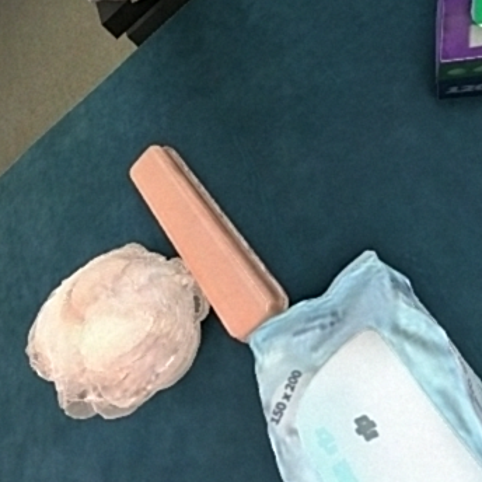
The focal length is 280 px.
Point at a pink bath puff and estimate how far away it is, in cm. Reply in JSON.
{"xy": [97, 345], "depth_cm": 16.9}
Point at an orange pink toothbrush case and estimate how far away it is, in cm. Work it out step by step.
Position in the image: (164, 192)
Endpoints: (180, 254), (225, 222)
Apparent span = sqrt((225 - 180)^2 + (254 - 222)^2) = 55 px
True span ≈ 4.4 cm
Distance from the camera = focal length * true span / apparent span = 280 * 4.4 / 55 = 22.4 cm
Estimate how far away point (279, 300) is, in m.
0.196
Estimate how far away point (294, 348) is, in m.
0.165
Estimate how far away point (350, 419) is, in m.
0.128
